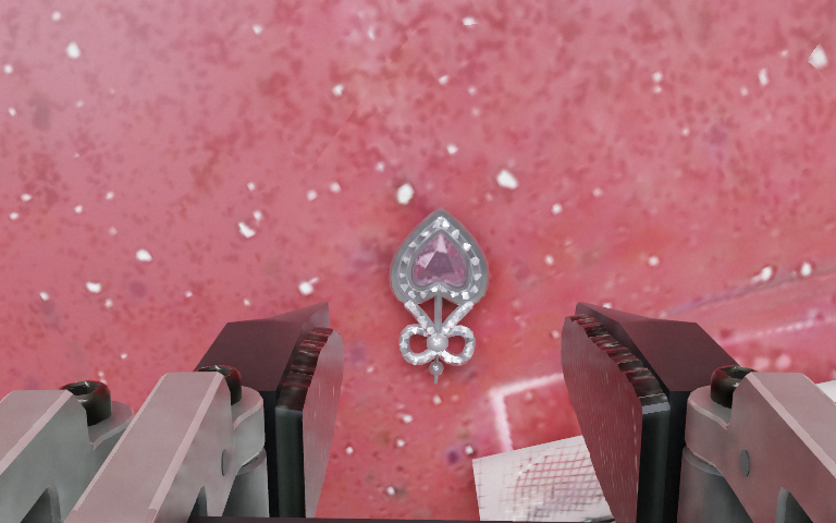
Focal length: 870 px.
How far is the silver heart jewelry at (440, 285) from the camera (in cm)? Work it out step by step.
Real size ~ 3.3 cm
Edge pixels: (429, 214), (453, 365)
Size in pixels = sqrt((453 - 429)**2 + (365 - 214)**2) = 153 px
Distance from the camera = focal length * real size / size in pixels = 870 * 3.3 / 153 = 18.8 cm
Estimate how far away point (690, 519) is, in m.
0.10
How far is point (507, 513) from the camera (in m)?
0.17
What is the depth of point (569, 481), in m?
0.18
